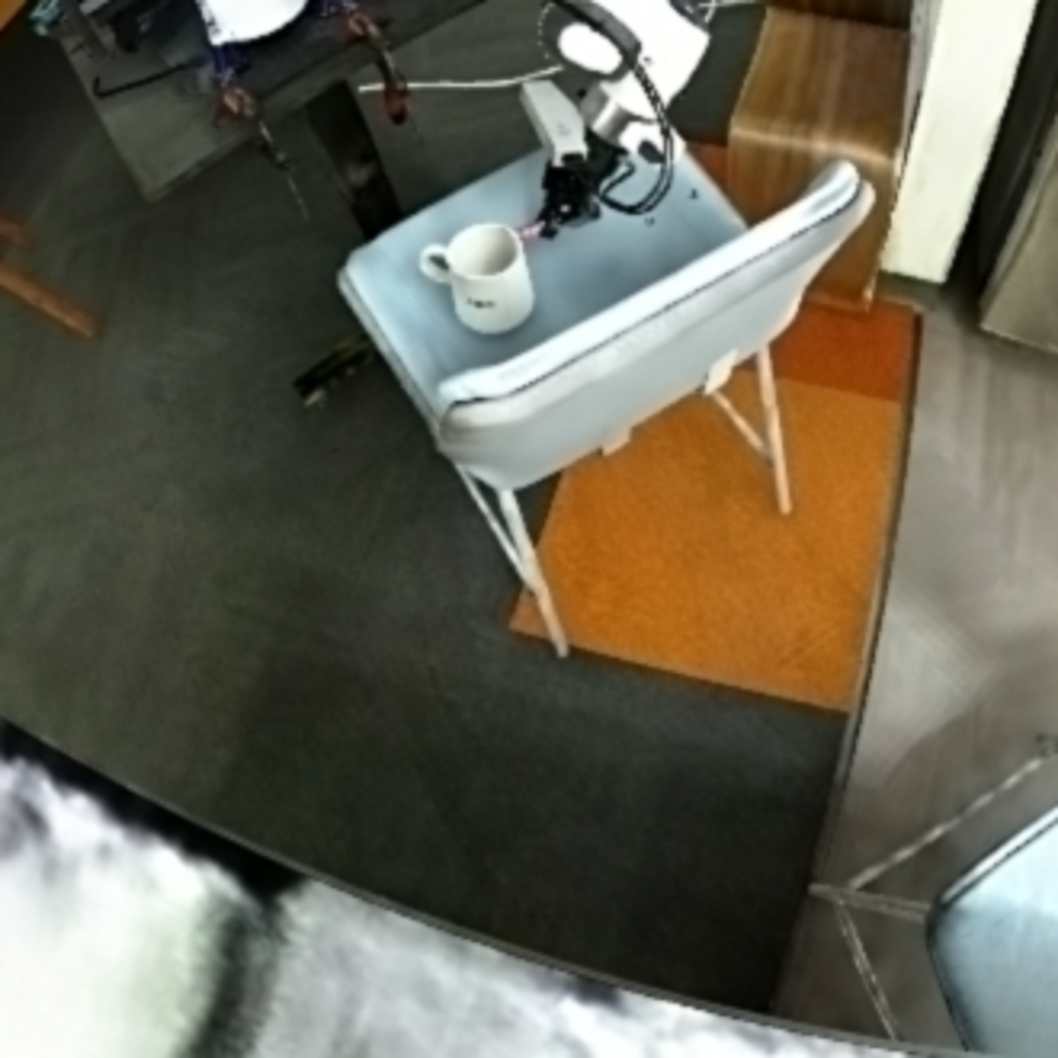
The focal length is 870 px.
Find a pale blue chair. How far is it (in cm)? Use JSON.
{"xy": [617, 319], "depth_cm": 68.0}
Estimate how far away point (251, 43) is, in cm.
118.5
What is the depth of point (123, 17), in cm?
132.0
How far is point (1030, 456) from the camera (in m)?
1.498
